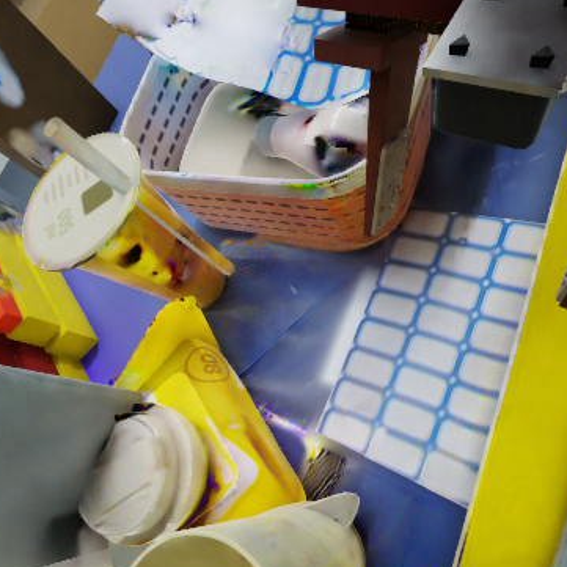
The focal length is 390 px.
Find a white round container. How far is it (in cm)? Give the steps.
Pixel: (139, 454)
Edges: (100, 455), (197, 499)
Size in pixels = sqrt((197 - 100)^2 + (499 - 455)^2) = 107 px
Physical size: about 7.1 cm
Distance = focal length * physical size / size in pixels = 390 * 7.1 / 107 = 25.9 cm
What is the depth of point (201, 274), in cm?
31.9
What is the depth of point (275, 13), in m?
0.241
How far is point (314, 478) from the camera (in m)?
0.278
